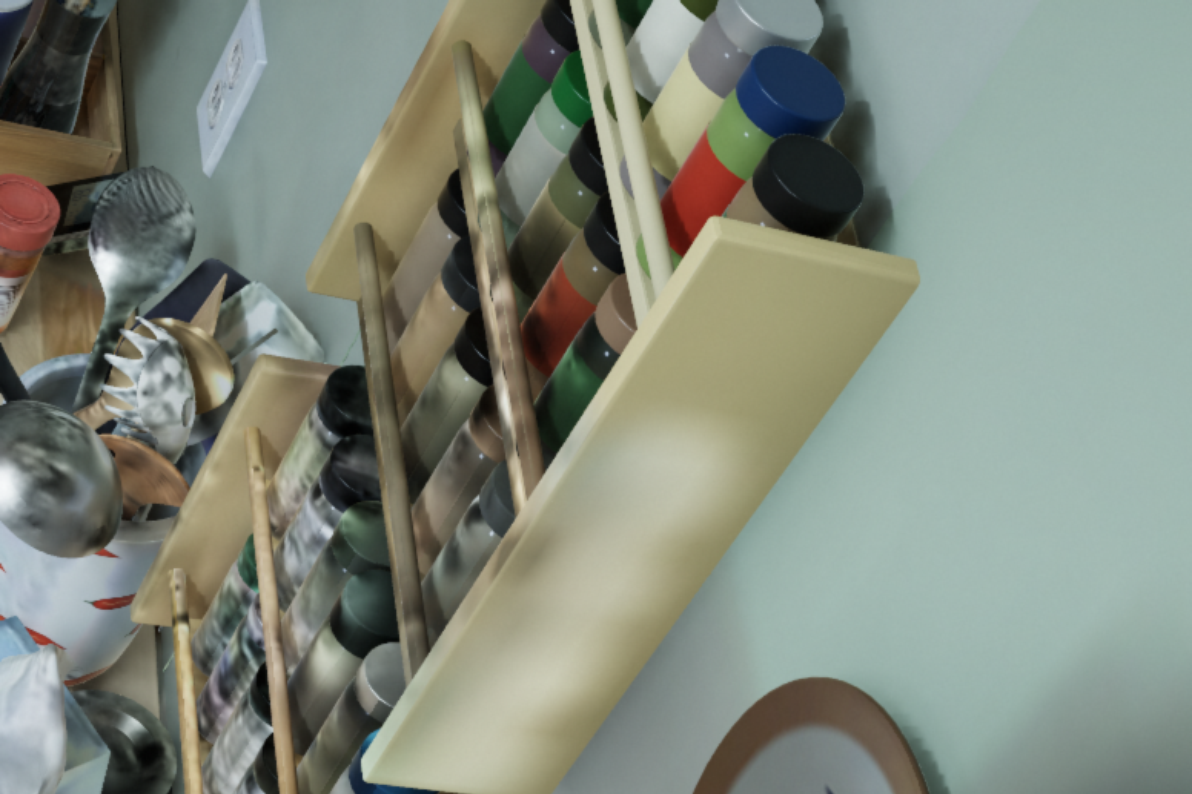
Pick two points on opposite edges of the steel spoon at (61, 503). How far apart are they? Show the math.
Real size ≈ 8.7 cm
Opposite edges: (61, 408), (61, 557)
Size in the image = 557 - 408 = 149 px
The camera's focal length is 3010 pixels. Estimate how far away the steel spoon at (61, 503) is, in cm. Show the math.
Distance = focal length · real size / size in the image = 3010 · 8.7 / 149 = 175.8 cm
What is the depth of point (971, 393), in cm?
112.9
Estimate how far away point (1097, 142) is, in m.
1.082
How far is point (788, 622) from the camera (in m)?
1.227
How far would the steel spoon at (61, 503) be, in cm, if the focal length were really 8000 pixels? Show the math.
Distance = focal length · real size / size in the image = 8000 · 8.7 / 149 = 467.1 cm
